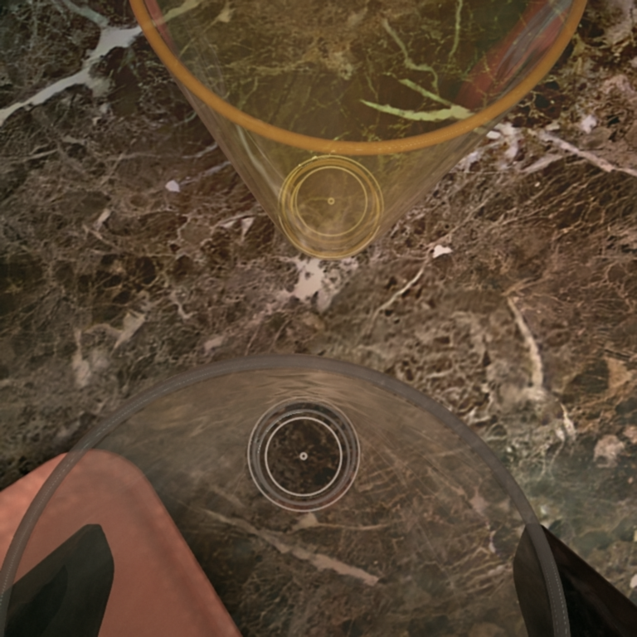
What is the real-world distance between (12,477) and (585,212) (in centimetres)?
30.1

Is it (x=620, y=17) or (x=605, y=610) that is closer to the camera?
(x=605, y=610)

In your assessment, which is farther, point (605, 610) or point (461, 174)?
point (461, 174)

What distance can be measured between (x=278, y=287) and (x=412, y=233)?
71 millimetres

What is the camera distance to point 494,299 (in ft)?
0.696

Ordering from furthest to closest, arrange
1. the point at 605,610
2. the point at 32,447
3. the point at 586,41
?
the point at 586,41
the point at 32,447
the point at 605,610

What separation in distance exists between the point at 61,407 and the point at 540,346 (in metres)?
0.228

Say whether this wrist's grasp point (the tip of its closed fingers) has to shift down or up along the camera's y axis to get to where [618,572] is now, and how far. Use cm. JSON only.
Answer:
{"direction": "down", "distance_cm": 6.6}

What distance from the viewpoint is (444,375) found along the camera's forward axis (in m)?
0.208

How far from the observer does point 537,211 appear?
217mm

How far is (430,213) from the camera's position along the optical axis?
21.6 centimetres

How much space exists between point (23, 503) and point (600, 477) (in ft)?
0.857

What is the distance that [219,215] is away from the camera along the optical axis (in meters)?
0.215

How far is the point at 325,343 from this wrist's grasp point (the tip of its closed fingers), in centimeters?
11.9

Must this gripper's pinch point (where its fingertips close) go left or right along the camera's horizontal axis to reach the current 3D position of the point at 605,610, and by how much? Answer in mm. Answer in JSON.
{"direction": "right", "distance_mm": 46}

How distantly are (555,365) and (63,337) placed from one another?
23.5 centimetres

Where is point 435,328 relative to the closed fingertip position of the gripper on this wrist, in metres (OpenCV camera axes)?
(0.057, -0.045, 0.114)

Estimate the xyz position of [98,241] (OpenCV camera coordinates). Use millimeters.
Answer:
(-107, -37, 214)

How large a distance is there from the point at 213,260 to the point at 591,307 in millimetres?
185

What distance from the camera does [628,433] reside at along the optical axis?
0.206 m

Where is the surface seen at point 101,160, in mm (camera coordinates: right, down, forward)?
(-108, -79, 218)

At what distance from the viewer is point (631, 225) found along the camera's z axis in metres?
0.217

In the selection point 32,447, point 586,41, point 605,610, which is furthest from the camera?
point 586,41

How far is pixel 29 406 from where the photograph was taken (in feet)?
0.673

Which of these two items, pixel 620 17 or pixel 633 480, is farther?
pixel 620 17

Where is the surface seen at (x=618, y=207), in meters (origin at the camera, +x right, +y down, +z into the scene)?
(0.149, -0.055, 0.217)

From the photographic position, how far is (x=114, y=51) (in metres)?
0.224
